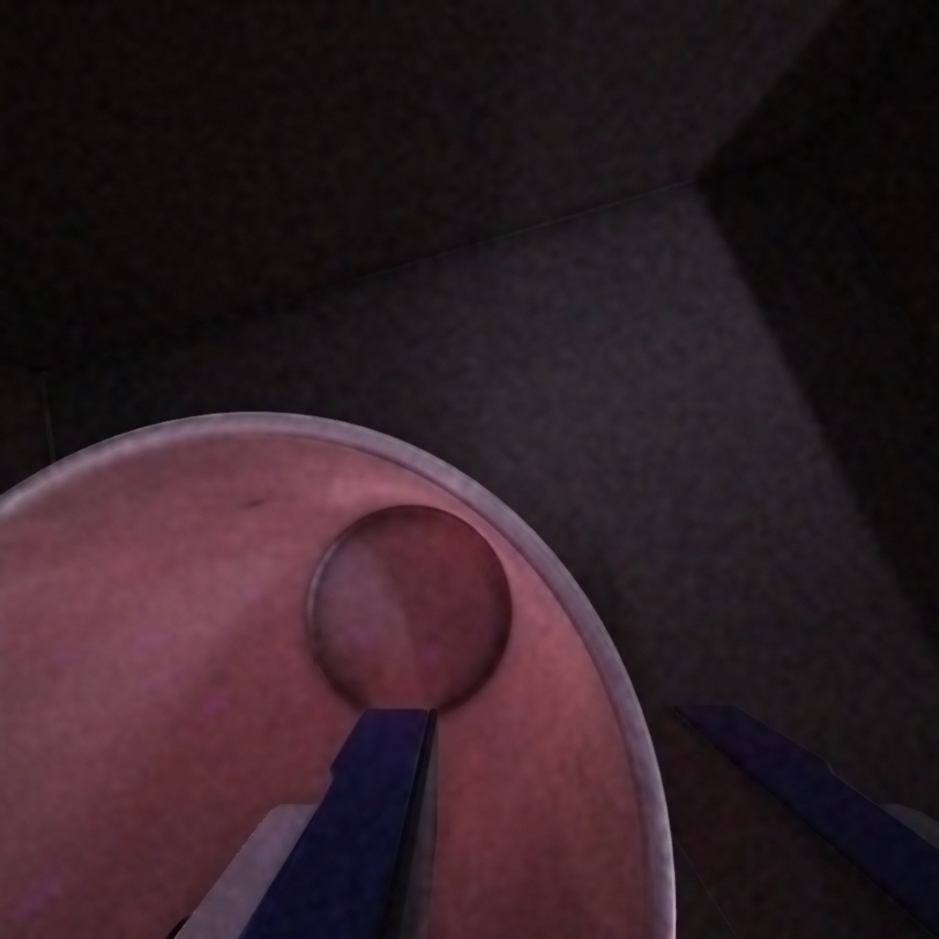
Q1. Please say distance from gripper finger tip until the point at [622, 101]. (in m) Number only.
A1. 0.182

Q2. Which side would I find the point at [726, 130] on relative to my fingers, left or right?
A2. right

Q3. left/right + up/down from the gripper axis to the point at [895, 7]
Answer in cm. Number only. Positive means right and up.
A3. 12.6, 20.3

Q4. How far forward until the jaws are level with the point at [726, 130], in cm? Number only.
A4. 5.7

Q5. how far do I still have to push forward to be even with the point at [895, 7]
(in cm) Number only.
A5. 3.0

